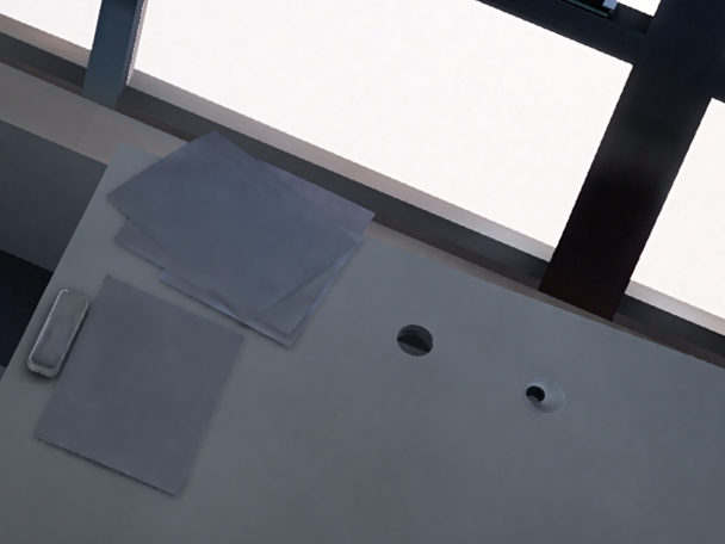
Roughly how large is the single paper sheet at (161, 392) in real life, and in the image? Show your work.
Real size ≈ 20.9 cm
Edge pixels: (70, 355), (212, 414)
Size in the image = √((212 − 70)² + (414 − 355)²) = 154 px
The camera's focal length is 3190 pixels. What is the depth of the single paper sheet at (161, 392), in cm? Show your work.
Distance = focal length × real size ÷ size in the image = 3190 × 20.9 ÷ 154 = 432.9 cm
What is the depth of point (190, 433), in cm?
429.5
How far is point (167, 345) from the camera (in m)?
4.37
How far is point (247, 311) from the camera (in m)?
4.42
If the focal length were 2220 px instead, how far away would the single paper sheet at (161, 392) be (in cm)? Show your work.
Distance = focal length × real size ÷ size in the image = 2220 × 20.9 ÷ 154 = 301.3 cm
